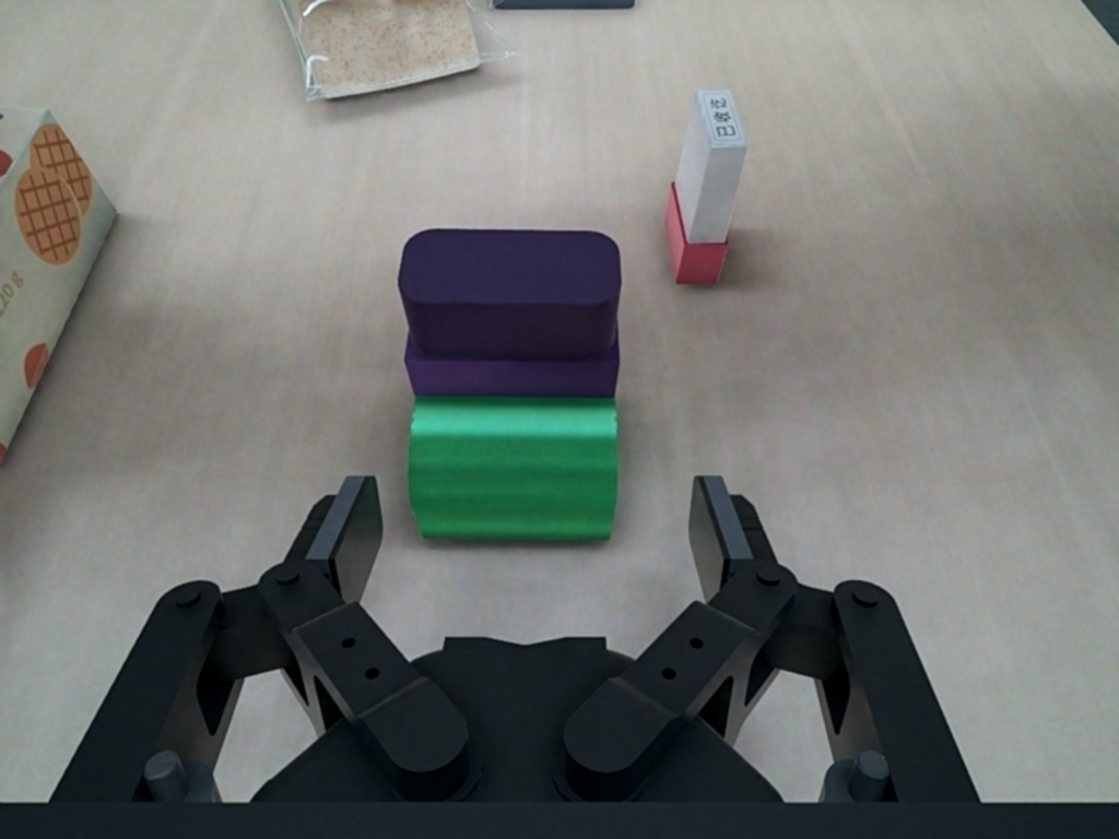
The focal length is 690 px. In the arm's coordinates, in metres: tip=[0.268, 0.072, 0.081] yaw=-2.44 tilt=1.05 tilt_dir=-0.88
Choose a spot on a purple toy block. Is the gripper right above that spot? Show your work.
Purple toy block: at (463, 299)
Spot straight below the gripper: (537, 544)
Offset right in the image ≈ -0.019 m
Offset up in the image ≈ 0.036 m
Image right, in the arm's axes = (cos(yaw), sin(yaw)) = (cos(-2.44), sin(-2.44)) = (-0.764, -0.645)
Image up, in the arm's axes = (-sin(yaw), cos(yaw)) = (0.645, -0.764)
Move = offset right * image right + offset up * image up = -0.019 * (-0.764, -0.645) + 0.036 * (0.645, -0.764) = (0.038, -0.015) m
Target = tip + move = (0.268, 0.072) + (0.038, -0.015) = (0.306, 0.057) m
Length of the move = sqrt(0.038^2 + (-0.015)^2) = 0.041 m
Lined up (within 0.02 m)? 0.041 >= 0.02, so no
